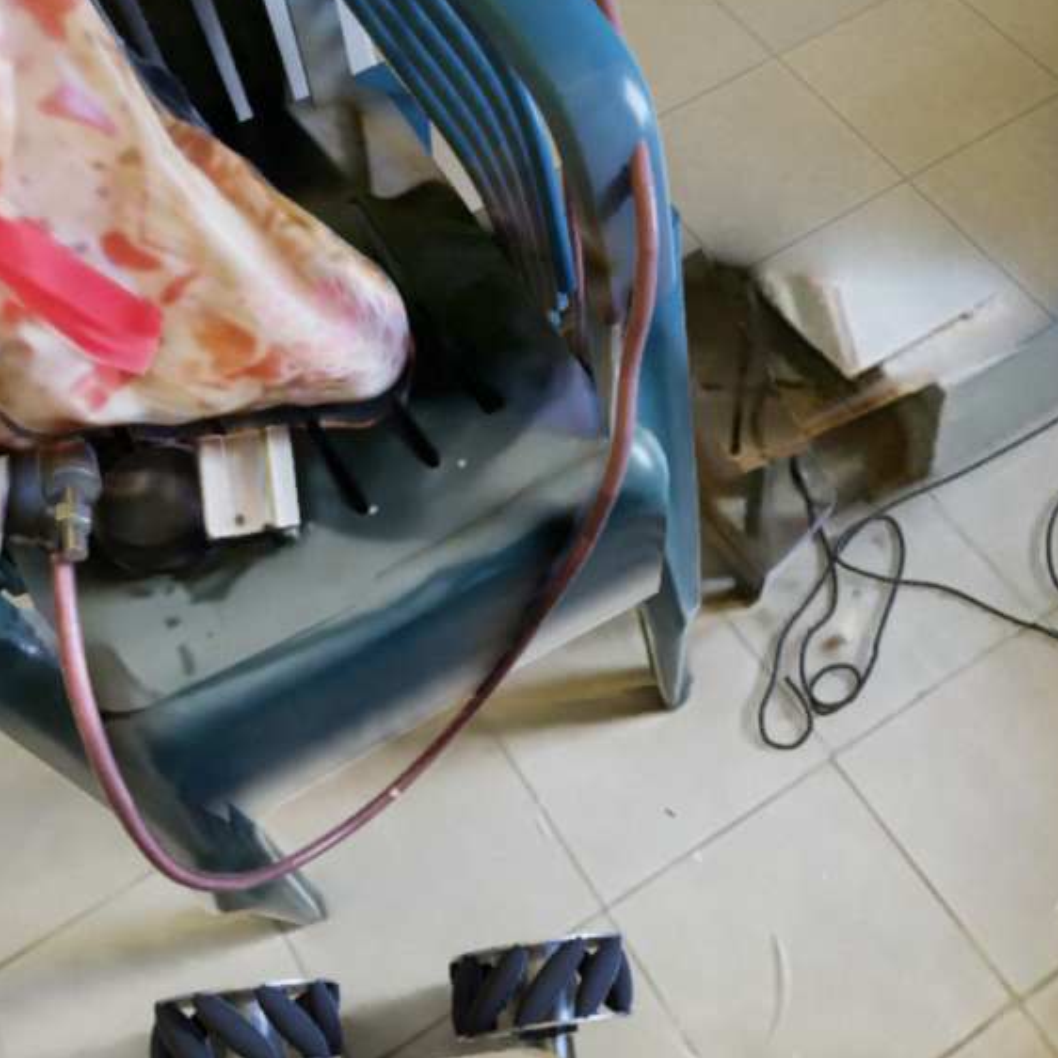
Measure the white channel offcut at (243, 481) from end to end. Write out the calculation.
True size: about 6.3 cm
Endpoints: (200, 488), (293, 475)
Apparent size = sqrt((293 - 200)^2 + (488 - 475)^2) = 94 px
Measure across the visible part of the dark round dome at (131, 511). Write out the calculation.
True size: about 7.8 cm
Endpoints: (127, 568), (136, 450)
Apparent size = sqrt((136 - 127)^2 + (568 - 450)^2) = 118 px
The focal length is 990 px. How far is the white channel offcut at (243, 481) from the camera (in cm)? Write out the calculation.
Depth = focal length * true size / apparent size = 990 * 6.3 / 94 = 66.4 cm
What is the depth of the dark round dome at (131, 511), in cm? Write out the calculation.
Depth = focal length * true size / apparent size = 990 * 7.8 / 118 = 65.4 cm
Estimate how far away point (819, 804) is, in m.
1.159
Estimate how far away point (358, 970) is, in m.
1.114
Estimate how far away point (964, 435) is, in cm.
133.4
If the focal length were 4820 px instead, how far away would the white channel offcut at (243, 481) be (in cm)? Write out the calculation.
Depth = focal length * true size / apparent size = 4820 * 6.3 / 94 = 323.0 cm
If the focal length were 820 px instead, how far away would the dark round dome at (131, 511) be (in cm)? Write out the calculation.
Depth = focal length * true size / apparent size = 820 * 7.8 / 118 = 54.2 cm
